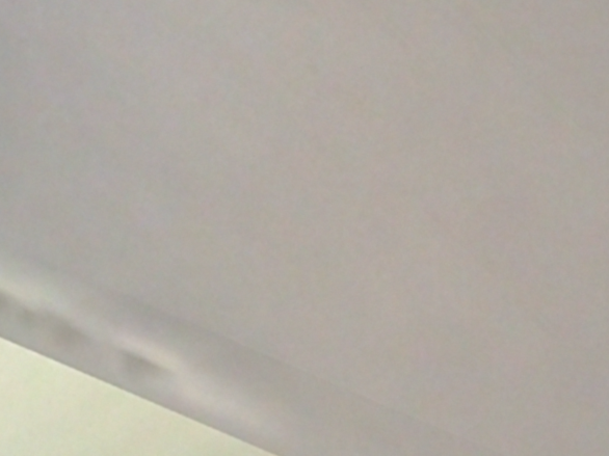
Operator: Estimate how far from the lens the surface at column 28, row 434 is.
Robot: 5.68 m
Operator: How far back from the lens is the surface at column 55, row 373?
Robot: 5.79 m
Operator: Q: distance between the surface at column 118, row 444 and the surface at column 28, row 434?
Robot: 0.12 m
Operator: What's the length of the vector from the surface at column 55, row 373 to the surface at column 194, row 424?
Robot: 0.22 m
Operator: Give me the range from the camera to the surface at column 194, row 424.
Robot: 5.67 m
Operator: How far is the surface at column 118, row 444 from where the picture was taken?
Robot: 5.65 m
